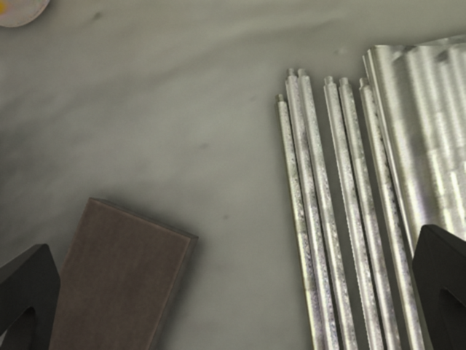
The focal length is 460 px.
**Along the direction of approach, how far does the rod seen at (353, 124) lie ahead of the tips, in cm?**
17.0 centimeters.

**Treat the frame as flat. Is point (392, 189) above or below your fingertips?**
Above.

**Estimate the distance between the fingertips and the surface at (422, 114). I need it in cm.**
20.5 centimeters.

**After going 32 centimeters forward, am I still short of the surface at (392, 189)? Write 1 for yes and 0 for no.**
0

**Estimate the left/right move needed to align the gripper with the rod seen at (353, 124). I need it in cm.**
Right: 7.7 centimeters.

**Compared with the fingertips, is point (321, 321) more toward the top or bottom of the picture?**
Bottom.

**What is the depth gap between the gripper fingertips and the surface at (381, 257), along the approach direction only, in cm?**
11.6 centimeters.

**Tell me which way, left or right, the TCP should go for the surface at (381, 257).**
Right.

